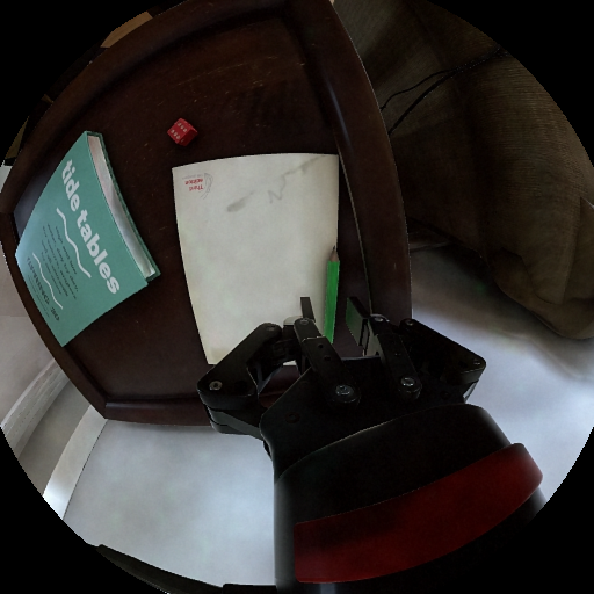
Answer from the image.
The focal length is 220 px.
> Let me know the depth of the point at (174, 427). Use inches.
About 11.0in.
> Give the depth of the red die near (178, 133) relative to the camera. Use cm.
Around 11.3cm.
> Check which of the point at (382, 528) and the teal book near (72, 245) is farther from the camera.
The teal book near (72, 245) is deeper.
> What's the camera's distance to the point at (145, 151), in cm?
Depth: 12.7cm.
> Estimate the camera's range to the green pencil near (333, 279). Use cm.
Close to 16.7cm.
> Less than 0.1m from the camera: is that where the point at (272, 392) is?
No
